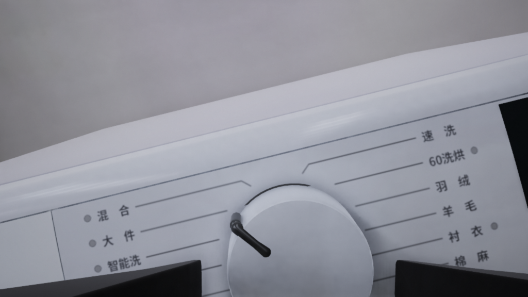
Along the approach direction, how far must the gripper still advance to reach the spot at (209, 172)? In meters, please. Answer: Around 0.023 meters forward.
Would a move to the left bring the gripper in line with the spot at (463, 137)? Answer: no
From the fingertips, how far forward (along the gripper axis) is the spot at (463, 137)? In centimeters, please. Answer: 2.2 centimeters more.
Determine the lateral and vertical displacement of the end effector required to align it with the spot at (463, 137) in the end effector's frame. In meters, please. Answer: The gripper should go 0.070 meters right and 0.049 meters up.
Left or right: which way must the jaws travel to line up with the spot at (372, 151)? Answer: Right, no doubt.
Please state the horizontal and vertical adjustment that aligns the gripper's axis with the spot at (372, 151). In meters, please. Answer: To center the spot at (372, 151) on the tool axis, the gripper moves 0.033 meters right and 0.043 meters up.
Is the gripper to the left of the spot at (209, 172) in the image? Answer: no
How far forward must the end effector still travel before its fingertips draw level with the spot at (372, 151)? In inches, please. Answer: 0.9 inches or so.
